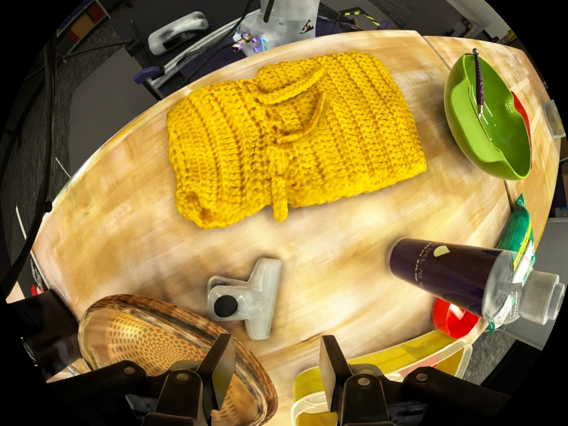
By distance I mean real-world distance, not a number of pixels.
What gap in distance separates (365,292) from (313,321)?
66mm

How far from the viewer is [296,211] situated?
198 millimetres

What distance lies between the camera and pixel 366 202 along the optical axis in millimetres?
201

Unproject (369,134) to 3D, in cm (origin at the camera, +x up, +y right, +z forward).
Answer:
(8.2, 8.9, 18.5)

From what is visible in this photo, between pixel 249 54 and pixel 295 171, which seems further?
pixel 249 54

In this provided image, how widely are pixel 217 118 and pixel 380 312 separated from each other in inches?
10.96

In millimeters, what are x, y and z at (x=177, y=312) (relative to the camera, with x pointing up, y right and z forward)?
(-72, -78, 120)

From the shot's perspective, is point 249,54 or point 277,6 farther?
point 249,54

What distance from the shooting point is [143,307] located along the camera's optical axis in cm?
12.1

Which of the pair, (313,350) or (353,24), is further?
(353,24)

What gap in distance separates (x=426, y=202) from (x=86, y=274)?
47.7 cm

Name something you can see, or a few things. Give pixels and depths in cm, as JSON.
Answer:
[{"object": "spoon", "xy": [480, 105], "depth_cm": 16.2}, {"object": "yellow cloth", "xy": [249, 154], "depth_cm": 17.4}, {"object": "purple pump bottle", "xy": [450, 277], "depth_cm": 10.2}]

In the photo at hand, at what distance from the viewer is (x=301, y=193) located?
0.179 metres

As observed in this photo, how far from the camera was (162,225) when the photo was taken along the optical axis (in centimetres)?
19.1

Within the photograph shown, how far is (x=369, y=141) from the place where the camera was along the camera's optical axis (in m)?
0.185

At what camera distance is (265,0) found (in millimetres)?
203

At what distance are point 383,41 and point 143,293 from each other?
0.498 m

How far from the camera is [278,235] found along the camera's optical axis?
19.6cm
